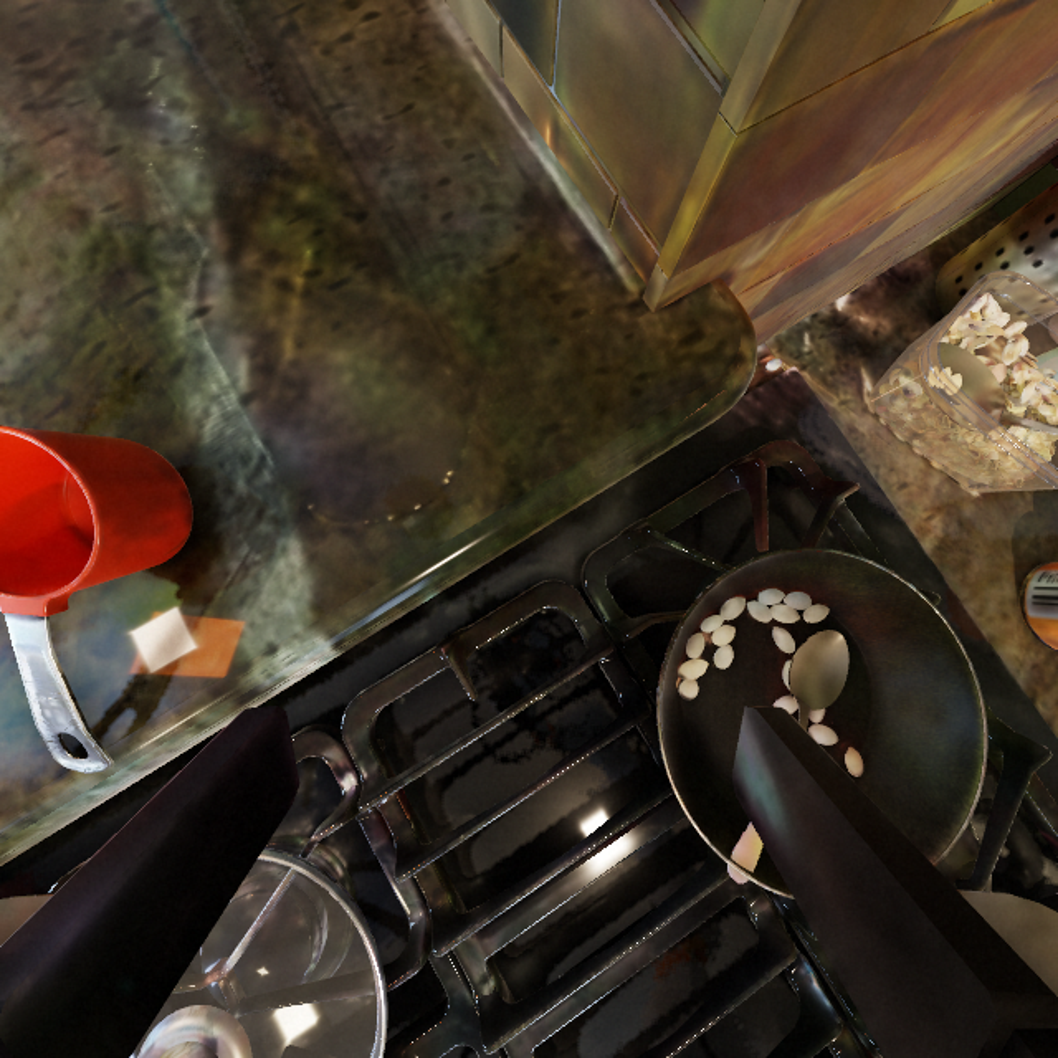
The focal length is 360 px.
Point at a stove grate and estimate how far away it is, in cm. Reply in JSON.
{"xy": [710, 896], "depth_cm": 26.4}
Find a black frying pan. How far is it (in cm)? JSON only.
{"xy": [919, 719], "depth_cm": 24.0}
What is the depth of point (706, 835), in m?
0.206
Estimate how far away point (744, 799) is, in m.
0.068
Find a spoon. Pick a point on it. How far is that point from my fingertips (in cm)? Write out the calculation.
Where the fingertips would meet: at (519, 700), depth ≈ 8.3 cm
Spoon: at (827, 665), depth ≈ 25.2 cm
Forward = object depth − fingertip depth = 25.2 − 8.3 = 16.9 cm
Right of the fingertips ≈ 21.0 cm
Down from the fingertips ≈ 5.6 cm
Straight-line distance = √(forward² + right² + down²) = √(16.9² + 21.0² + 5.6²) = 27.5 cm
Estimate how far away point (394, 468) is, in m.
0.153
